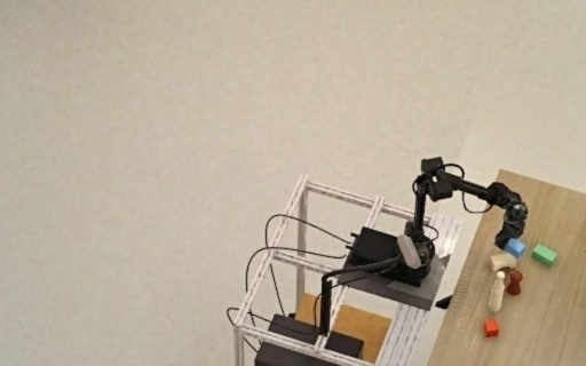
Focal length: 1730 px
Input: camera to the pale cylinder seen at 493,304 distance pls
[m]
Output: 4.26 m.
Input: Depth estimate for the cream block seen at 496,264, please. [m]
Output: 4.34 m or so.
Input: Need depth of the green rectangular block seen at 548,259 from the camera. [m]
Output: It's roughly 4.35 m from the lens.
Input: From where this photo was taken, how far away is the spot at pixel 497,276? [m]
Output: Around 4.18 m.
